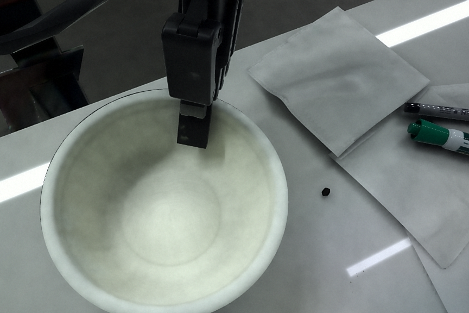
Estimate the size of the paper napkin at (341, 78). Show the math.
True span ≈ 11.8 cm
Endpoints: (293, 34), (383, 118)
Span in the image = √((383 - 293)² + (118 - 34)²) = 123 px
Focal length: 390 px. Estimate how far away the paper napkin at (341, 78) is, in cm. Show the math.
Distance = focal length × true span / span in the image = 390 × 11.8 / 123 = 37.4 cm
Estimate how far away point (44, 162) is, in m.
0.33
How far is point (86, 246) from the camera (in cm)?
25.8
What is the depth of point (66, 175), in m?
0.26
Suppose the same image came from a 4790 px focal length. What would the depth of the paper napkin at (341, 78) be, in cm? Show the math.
Distance = focal length × true span / span in the image = 4790 × 11.8 / 123 = 459.5 cm
